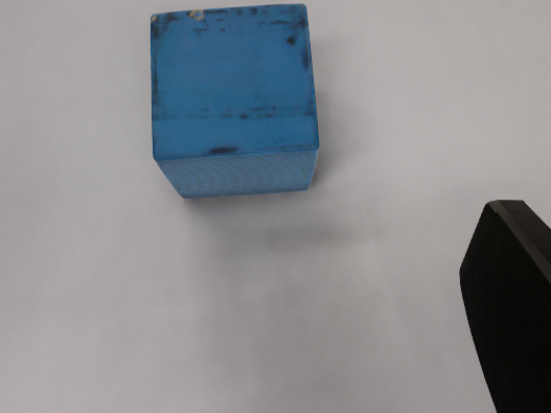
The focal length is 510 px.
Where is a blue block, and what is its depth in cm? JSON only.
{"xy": [255, 111], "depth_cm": 15.4}
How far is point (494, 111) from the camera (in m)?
0.206
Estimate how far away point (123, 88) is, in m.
0.211
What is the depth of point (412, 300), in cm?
19.0
